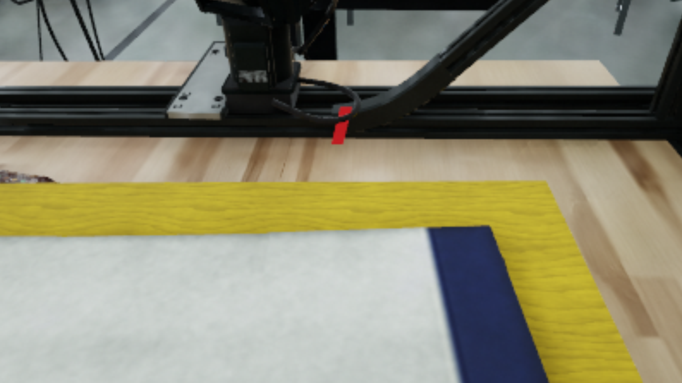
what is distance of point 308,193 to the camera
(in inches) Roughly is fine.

9 inches

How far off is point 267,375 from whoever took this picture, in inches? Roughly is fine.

5 inches

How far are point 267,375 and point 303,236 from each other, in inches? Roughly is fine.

2 inches

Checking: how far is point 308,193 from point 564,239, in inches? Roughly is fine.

4 inches

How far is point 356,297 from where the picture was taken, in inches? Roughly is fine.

6 inches

